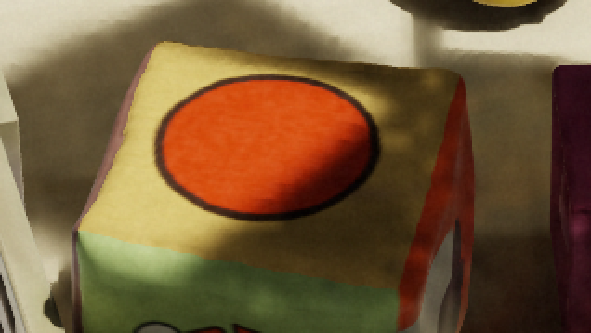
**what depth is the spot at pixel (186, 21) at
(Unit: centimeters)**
103.5

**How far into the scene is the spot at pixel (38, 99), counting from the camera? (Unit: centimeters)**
101.0

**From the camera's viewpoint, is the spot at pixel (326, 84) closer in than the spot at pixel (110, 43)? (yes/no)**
yes

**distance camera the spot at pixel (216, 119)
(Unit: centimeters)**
87.7

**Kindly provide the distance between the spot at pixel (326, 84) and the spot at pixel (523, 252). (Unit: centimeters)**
9.8

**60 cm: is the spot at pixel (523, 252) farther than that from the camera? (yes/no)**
yes

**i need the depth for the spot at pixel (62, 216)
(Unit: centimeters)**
97.3

